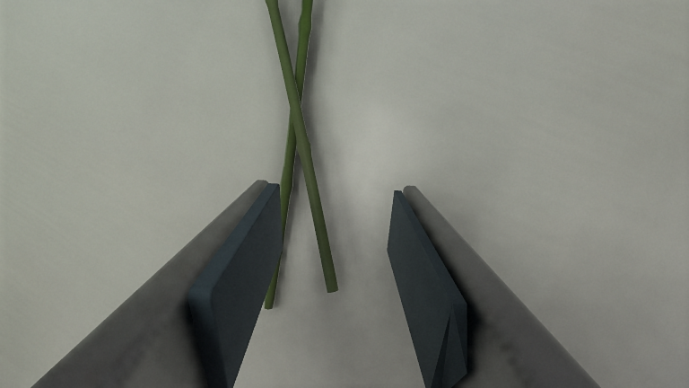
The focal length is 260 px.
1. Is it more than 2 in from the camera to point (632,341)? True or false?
true
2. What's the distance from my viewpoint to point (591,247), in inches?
Approximately 4.4 in.
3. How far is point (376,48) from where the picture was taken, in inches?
5.1 in or so.
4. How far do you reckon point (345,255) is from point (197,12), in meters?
Best guess: 0.154 m.
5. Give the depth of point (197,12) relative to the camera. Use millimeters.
Somewhere near 145 mm.
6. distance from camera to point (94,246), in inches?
I'd say 6.0 in.
